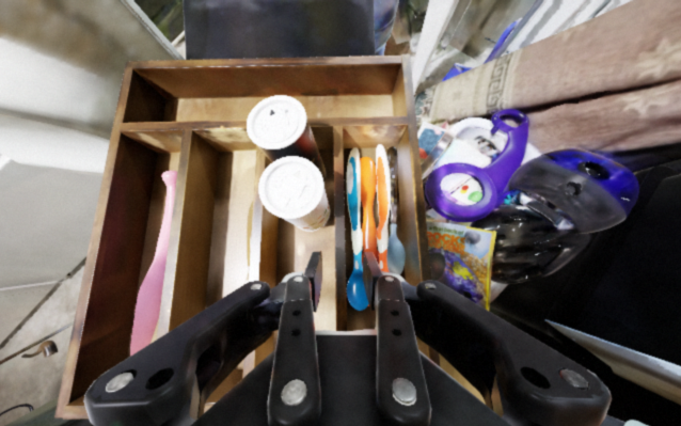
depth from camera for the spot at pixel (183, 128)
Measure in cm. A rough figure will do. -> That's 19 centimeters.
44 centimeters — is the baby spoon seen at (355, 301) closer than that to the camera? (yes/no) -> yes
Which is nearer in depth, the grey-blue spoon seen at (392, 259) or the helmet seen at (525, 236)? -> That's the grey-blue spoon.
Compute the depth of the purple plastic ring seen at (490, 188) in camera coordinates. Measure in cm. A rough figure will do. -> Depth: 55 centimeters.
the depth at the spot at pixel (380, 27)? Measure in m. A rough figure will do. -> I'd estimate 0.68 meters.
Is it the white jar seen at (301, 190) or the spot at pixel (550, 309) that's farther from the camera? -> The spot at pixel (550, 309) is farther.
